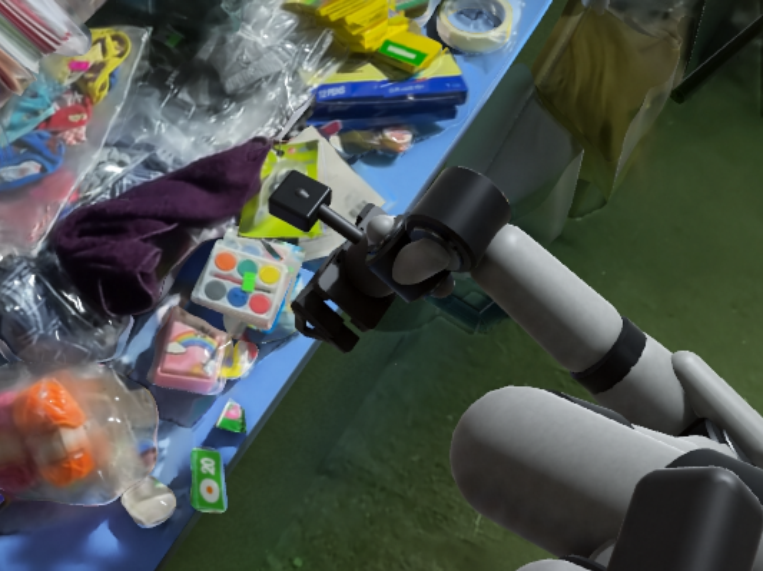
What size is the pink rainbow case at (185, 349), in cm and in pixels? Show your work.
Actual size: about 8.3 cm
Edge pixels: (154, 342), (230, 361)
Size in the image = sqrt((230 - 154)^2 + (361 - 342)^2) = 78 px
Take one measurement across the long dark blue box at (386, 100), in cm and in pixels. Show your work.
Actual size: about 7.0 cm
Edge pixels: (385, 78), (389, 132)
Size in the image = sqrt((389 - 385)^2 + (132 - 78)^2) = 54 px
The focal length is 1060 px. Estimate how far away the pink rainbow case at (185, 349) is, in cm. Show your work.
Distance from the camera = focal length * actual size / size in the image = 1060 * 8.3 / 78 = 112.8 cm
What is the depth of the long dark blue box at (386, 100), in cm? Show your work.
Distance from the camera = focal length * actual size / size in the image = 1060 * 7.0 / 54 = 137.4 cm
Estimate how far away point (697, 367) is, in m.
0.81
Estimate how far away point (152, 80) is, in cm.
127.8
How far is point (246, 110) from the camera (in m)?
1.27
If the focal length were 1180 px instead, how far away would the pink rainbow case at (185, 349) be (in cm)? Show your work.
Distance from the camera = focal length * actual size / size in the image = 1180 * 8.3 / 78 = 125.6 cm
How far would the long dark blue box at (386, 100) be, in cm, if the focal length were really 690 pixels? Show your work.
Distance from the camera = focal length * actual size / size in the image = 690 * 7.0 / 54 = 89.4 cm
